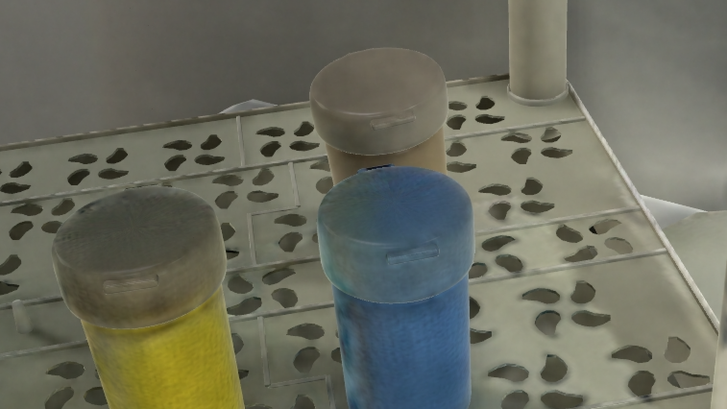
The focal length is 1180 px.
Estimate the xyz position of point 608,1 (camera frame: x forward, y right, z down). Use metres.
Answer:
(0.368, 0.077, -0.064)

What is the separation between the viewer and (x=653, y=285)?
0.283 m

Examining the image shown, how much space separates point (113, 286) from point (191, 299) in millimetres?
15

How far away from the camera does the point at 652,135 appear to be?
384 millimetres

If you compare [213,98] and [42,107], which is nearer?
[213,98]

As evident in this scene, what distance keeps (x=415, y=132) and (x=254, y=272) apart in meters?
0.065

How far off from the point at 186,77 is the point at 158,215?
0.895 feet

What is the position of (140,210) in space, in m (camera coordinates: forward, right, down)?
(0.230, -0.043, 0.001)

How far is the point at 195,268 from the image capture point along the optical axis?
219 mm

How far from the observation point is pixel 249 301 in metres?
0.345

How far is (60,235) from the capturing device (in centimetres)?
22.6

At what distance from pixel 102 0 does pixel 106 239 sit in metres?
0.296

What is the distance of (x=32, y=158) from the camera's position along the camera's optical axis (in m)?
0.360

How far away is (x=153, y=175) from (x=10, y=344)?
7.7 centimetres

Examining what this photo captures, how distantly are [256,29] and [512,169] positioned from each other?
0.529 ft

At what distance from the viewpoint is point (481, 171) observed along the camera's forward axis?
332 millimetres

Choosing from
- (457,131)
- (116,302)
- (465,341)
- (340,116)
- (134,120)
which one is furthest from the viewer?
(134,120)

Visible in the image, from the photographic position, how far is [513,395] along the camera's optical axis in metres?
0.303

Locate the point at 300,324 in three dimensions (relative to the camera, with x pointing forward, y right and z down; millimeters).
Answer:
(283, -15, 29)

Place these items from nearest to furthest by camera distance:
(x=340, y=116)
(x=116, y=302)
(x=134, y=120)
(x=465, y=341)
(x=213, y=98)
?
(x=116, y=302), (x=465, y=341), (x=340, y=116), (x=213, y=98), (x=134, y=120)

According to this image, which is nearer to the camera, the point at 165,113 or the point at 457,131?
the point at 457,131

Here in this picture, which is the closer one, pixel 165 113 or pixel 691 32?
pixel 691 32

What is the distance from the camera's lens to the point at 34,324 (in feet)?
0.957
